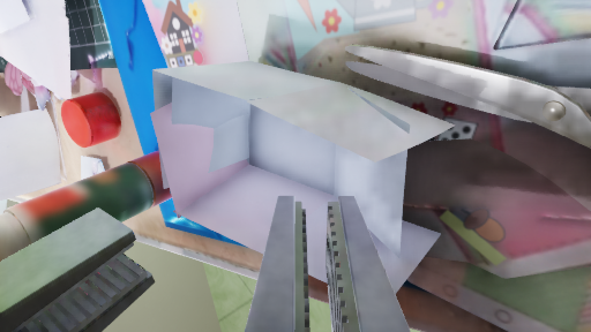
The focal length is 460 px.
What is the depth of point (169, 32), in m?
0.232
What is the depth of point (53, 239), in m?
0.162
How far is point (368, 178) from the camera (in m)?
0.163
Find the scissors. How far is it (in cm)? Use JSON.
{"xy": [553, 105], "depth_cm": 12.5}
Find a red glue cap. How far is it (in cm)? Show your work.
Position in the image: (85, 114)
Edges: (64, 127), (117, 110)
Size in the image = sqrt((117 - 64)**2 + (127 - 110)**2) = 56 px
True size ~ 3.7 cm
Depth = focal length * true size / size in the image = 460 * 3.7 / 56 = 30.4 cm
